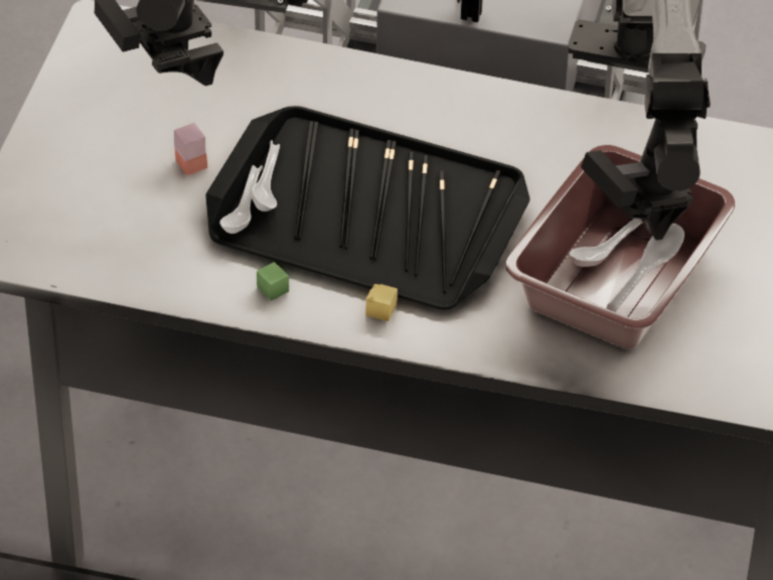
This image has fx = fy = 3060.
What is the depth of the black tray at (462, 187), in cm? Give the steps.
Physical size ≈ 42.6 cm
Opposite edges: (224, 163), (506, 246)
Apparent size = √((506 − 224)² + (246 − 163)²) = 294 px
Distance from the camera = focal length × physical size ÷ apparent size = 3060 × 42.6 ÷ 294 = 443.4 cm
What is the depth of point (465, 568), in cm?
484.3
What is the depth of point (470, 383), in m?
4.148
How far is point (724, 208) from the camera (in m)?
4.248
